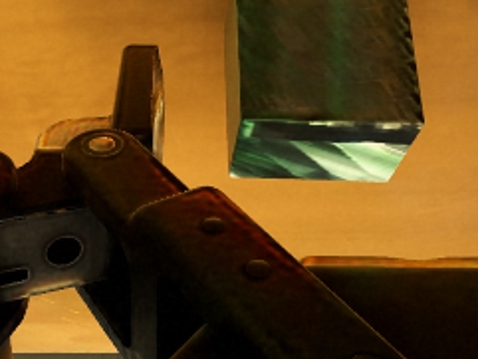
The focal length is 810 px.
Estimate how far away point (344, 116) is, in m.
0.163
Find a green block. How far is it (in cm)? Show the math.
Position in the image: (338, 48)
Edges: (224, 68), (418, 74)
Apparent span = √((418 - 224)² + (74 - 68)²) = 194 px
Physical span ≈ 4.4 cm
Distance = focal length · physical span / apparent span = 810 · 4.4 / 194 = 18.4 cm
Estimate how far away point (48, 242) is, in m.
0.117
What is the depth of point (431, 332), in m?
0.089
